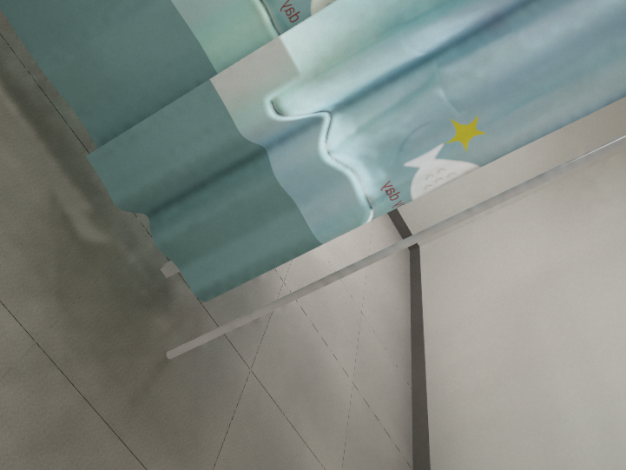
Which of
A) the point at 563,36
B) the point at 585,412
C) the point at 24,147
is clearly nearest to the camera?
the point at 563,36

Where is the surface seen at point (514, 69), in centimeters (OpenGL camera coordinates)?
(46.1, 37.7, -132.0)

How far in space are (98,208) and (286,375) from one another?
95.5 centimetres

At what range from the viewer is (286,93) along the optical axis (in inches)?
54.45

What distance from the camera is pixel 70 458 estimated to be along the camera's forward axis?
51.49 inches

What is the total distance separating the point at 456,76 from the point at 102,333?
3.526ft

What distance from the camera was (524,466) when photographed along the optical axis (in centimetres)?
261.5

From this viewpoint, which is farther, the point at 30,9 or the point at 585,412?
the point at 585,412

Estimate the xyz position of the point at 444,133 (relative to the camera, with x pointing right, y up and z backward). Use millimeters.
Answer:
(320, 248, -1422)

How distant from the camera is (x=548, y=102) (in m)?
1.344

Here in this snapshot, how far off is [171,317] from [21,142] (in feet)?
2.089

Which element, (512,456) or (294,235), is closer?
(294,235)

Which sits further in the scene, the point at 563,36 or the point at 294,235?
the point at 294,235

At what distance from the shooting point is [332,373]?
2.632m

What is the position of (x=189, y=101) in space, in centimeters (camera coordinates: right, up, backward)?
(-29.9, 32.6, -144.5)

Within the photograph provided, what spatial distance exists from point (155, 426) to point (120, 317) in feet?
0.977

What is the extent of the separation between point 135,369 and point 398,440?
5.779ft

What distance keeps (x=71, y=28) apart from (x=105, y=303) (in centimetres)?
70.4

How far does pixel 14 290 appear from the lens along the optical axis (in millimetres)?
1363

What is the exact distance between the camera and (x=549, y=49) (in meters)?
1.290

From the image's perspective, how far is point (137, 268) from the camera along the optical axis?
5.812 feet

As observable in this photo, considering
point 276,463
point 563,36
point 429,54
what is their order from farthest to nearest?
point 276,463 > point 429,54 > point 563,36

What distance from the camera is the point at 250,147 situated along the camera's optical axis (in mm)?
1504
